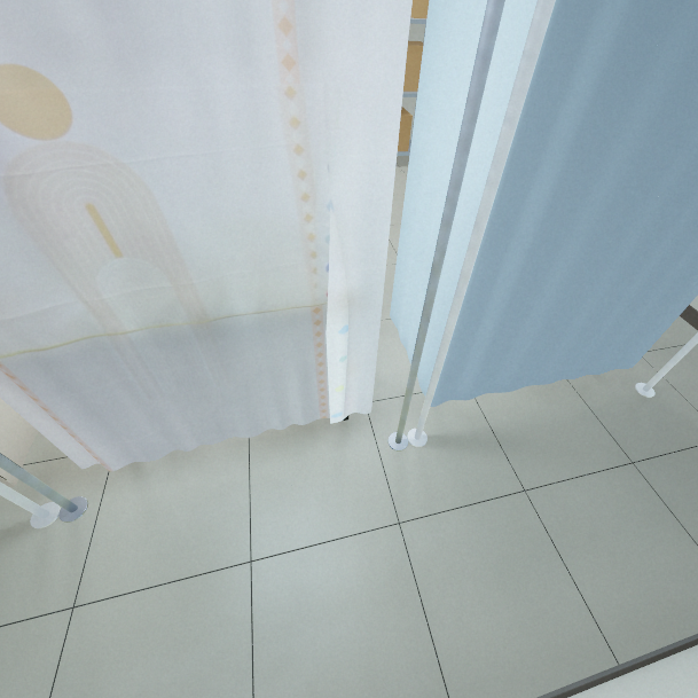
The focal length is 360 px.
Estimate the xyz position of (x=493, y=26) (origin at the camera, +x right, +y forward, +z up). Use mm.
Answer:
(236, 543, 524)

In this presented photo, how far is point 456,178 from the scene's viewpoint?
0.723 metres

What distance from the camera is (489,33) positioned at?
21.65 inches

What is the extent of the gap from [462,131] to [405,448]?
48.87 inches

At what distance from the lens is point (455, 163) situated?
0.707 meters

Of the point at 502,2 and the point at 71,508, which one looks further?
the point at 71,508

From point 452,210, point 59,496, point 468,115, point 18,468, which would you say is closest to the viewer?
point 468,115

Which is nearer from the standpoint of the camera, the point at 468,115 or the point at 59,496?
the point at 468,115

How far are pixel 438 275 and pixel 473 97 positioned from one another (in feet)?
1.293

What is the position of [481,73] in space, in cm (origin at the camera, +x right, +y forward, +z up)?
(23.5, 59.0, 48.2)

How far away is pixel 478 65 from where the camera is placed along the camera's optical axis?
0.584m

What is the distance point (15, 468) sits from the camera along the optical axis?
3.768 ft

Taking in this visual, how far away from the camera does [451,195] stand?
753 millimetres

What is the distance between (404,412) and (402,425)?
0.329ft

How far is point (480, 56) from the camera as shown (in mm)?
574

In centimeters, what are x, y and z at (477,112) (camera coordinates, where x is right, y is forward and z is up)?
(24.3, 63.6, 44.3)

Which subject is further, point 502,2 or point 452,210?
point 452,210

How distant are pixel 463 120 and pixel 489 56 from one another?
0.102m

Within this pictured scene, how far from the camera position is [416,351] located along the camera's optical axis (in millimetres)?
1129

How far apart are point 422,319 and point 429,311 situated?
0.130ft

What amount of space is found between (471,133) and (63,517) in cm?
178.5

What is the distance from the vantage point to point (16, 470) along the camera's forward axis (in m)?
1.154

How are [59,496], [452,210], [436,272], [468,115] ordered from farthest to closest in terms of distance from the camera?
[59,496] → [436,272] → [452,210] → [468,115]
